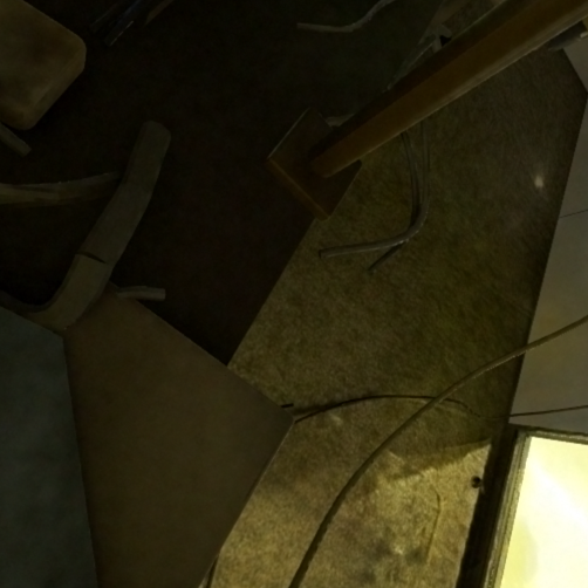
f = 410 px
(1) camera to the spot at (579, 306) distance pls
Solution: Roughly 163 centimeters.
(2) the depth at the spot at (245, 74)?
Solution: Roughly 27 centimeters.
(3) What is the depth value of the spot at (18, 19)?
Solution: Roughly 19 centimeters.
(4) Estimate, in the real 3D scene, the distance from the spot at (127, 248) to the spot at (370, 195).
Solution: Roughly 122 centimeters.
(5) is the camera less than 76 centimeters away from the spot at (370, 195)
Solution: No.
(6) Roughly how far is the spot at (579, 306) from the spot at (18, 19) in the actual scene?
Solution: Roughly 198 centimeters.
